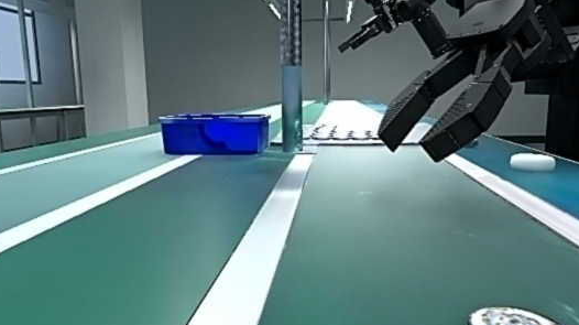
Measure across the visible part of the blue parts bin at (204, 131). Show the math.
Physical span ≈ 21.5 cm
Edge pixels: (162, 134), (268, 134)
Span in pixels = 268 - 162 = 106 px
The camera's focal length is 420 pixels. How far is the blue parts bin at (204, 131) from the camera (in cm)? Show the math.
Depth = focal length * physical span / span in pixels = 420 * 21.5 / 106 = 85.2 cm
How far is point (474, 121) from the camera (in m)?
0.355
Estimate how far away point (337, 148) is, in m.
0.932
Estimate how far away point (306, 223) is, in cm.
40.6
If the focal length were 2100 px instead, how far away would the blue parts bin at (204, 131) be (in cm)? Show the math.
Depth = focal length * physical span / span in pixels = 2100 * 21.5 / 106 = 425.9 cm
